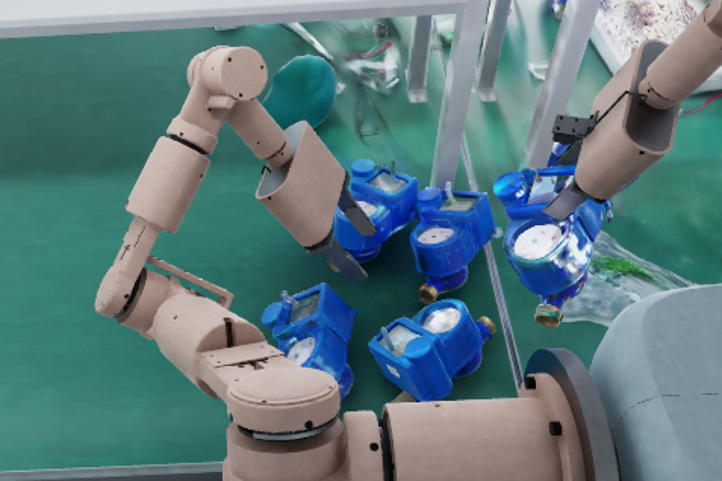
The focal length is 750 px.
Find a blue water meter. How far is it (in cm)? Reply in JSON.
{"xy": [441, 348], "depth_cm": 103.5}
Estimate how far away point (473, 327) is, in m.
1.077
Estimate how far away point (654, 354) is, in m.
0.508
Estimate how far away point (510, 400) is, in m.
0.568
